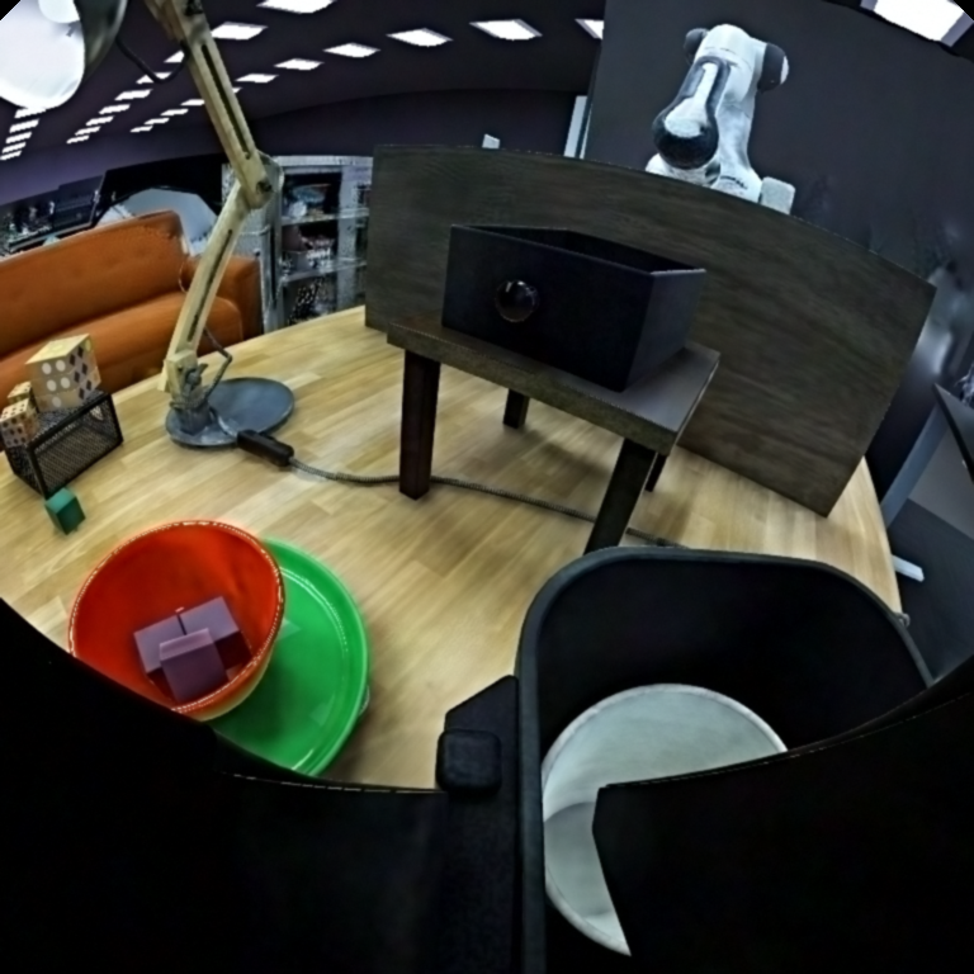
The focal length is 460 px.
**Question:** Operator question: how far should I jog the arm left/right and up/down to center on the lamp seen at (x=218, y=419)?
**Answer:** That's 10.5 inches to the left and 3.7 inches up.

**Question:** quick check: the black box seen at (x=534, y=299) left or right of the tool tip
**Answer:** It's right for the black box seen at (x=534, y=299).

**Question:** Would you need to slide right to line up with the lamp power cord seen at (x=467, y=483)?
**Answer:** No.

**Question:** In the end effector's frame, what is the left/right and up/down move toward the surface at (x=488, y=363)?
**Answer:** The sideways and vertical offset from the gripper's axis to the surface at (x=488, y=363) is 0.2 inches to the left and 4.4 inches up.

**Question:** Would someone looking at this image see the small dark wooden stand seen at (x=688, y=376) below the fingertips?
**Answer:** No.

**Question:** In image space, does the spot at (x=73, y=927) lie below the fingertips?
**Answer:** Yes.

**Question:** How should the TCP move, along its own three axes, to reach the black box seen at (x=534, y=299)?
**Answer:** Using the gripper's own axes, the move from the fingertips to the black box seen at (x=534, y=299) is 0.8 inches to the right, 5.7 inches up and 7.2 inches forward.

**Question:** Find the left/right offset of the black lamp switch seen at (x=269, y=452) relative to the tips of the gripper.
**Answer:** It's 7.8 inches to the left.

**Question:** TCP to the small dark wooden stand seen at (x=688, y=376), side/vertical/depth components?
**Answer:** To get to the small dark wooden stand seen at (x=688, y=376): 5.1 inches to the right, 4.5 inches up and 9.2 inches forward.

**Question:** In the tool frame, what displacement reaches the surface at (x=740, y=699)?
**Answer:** Using the gripper's own axes, the move from the fingertips to the surface at (x=740, y=699) is 3.7 inches to the right, 1.4 inches down and 3.2 inches forward.

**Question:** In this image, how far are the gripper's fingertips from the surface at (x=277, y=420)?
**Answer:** Approximately 17.2 inches.

